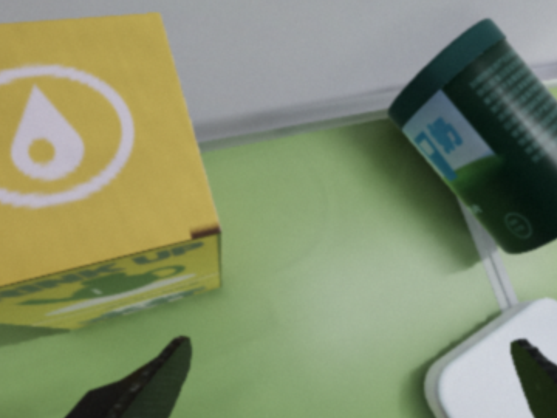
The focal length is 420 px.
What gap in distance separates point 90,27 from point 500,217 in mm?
274

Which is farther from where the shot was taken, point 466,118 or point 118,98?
point 466,118

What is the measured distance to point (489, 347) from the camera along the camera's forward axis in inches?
11.18

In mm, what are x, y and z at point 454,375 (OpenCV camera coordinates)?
(126, 119, 275)

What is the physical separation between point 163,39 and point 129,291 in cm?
11.8

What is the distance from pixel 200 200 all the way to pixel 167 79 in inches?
1.98

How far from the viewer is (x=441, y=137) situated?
295 millimetres

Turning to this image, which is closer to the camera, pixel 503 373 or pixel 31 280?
pixel 31 280

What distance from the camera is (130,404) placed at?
98 millimetres

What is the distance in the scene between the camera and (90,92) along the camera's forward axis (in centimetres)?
16.6

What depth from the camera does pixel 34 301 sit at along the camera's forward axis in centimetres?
17.6

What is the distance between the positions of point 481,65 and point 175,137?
22.0 centimetres

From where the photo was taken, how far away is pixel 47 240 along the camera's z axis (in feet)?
0.487

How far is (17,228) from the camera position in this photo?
0.488 feet

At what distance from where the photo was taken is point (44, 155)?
0.157 metres

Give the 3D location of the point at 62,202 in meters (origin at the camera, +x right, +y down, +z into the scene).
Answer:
(-0.070, -0.002, 0.153)

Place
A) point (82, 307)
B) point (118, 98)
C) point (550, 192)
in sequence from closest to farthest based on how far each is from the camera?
point (118, 98) < point (82, 307) < point (550, 192)
